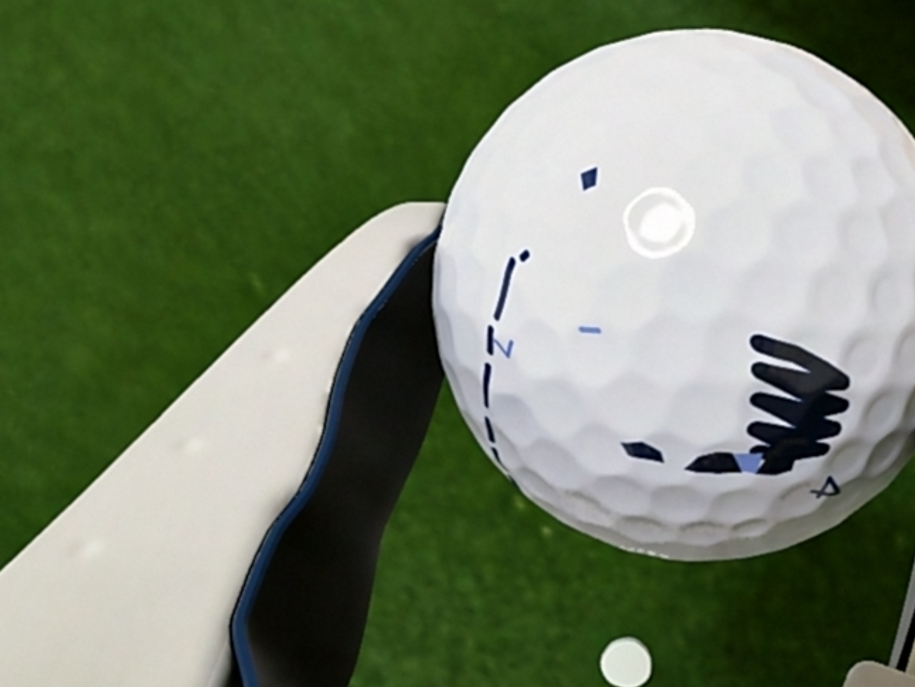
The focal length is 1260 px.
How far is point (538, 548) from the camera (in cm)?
20.3
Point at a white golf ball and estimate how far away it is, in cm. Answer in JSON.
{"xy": [759, 343], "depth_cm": 8.4}
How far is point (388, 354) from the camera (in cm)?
9.6
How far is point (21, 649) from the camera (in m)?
0.068
